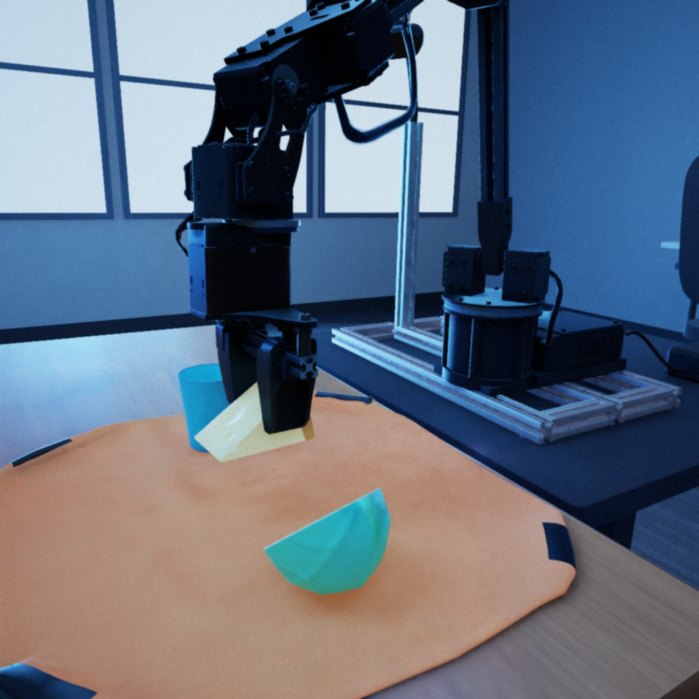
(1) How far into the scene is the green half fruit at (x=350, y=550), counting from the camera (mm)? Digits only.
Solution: 234
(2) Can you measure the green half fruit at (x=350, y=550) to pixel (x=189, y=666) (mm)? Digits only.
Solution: 73
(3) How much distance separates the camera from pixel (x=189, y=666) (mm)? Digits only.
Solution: 218
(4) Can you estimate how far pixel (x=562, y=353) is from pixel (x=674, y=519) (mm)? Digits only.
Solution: 1511
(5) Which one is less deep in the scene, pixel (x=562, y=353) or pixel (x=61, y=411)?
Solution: pixel (x=61, y=411)
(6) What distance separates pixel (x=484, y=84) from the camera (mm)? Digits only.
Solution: 489
